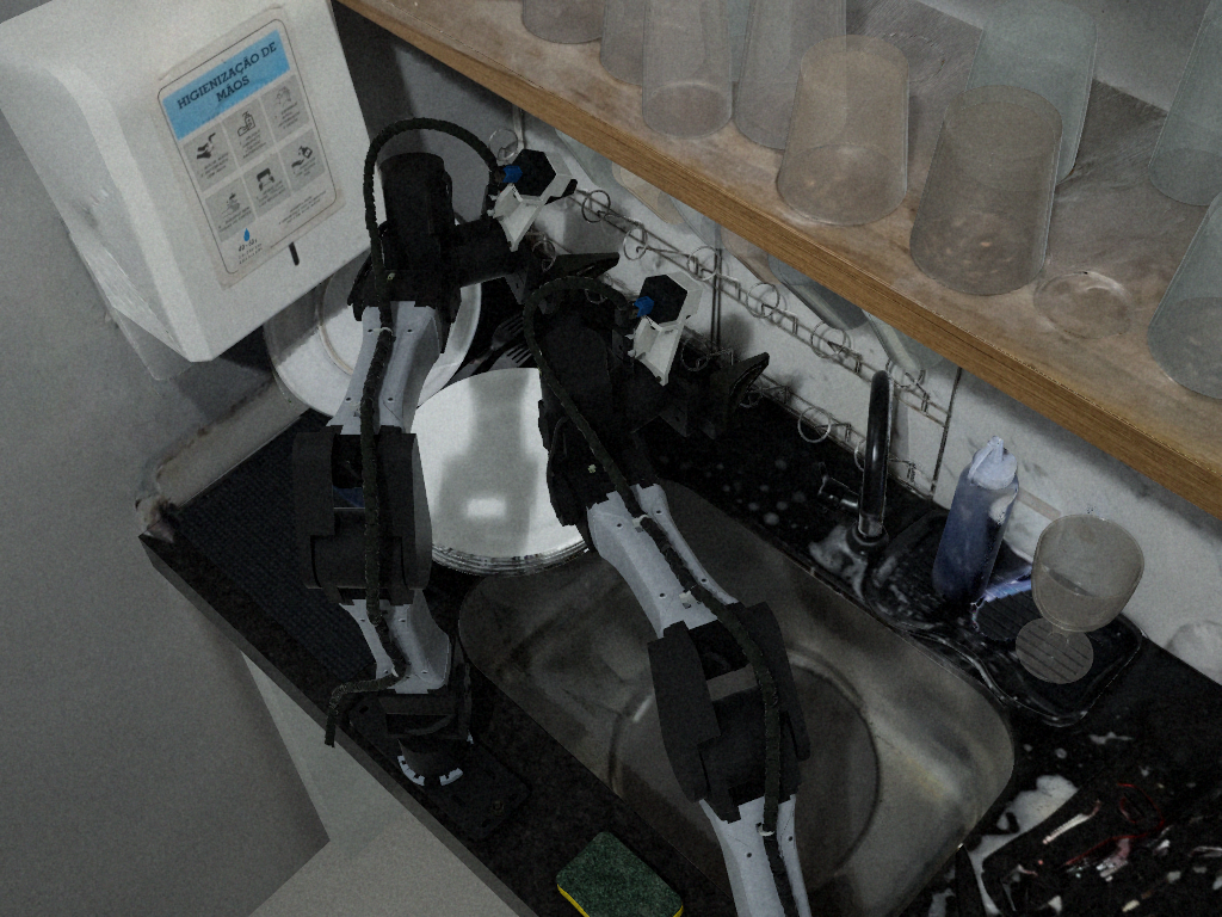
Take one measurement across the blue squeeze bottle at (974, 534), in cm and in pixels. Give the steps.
Real span ≈ 5.7 cm
Edges: (945, 526), (1001, 543)
Span in the image = √((1001 − 945)² + (543 − 526)²) = 59 px
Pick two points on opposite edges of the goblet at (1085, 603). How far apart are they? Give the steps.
Real span ≈ 8.1 cm
Edges: (1031, 585), (1117, 614)
Span in the image = √((1117 − 1031)² + (614 − 585)²) = 91 px
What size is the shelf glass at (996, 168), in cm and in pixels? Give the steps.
Real span ≈ 13.5 cm
Edges: (966, 292), (1017, 87)
Span in the image = √((1017 − 966)² + (292 − 87)²) = 211 px
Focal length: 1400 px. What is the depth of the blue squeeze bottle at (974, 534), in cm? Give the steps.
Depth = focal length × real span / span in the image = 1400 × 5.7 / 59 = 135.3 cm
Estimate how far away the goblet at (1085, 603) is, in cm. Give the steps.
Depth = focal length × real span / span in the image = 1400 × 8.1 / 91 = 124.6 cm
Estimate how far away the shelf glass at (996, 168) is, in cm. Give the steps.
Depth = focal length × real span / span in the image = 1400 × 13.5 / 211 = 89.6 cm
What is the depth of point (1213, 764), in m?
1.349
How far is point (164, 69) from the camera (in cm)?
115.6
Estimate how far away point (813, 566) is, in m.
1.515
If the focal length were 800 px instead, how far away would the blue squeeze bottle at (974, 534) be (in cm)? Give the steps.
Depth = focal length × real span / span in the image = 800 × 5.7 / 59 = 77.3 cm
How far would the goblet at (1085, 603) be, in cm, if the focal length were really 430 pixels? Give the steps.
Depth = focal length × real span / span in the image = 430 × 8.1 / 91 = 38.3 cm
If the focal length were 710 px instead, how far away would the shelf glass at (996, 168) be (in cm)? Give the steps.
Depth = focal length × real span / span in the image = 710 × 13.5 / 211 = 45.4 cm
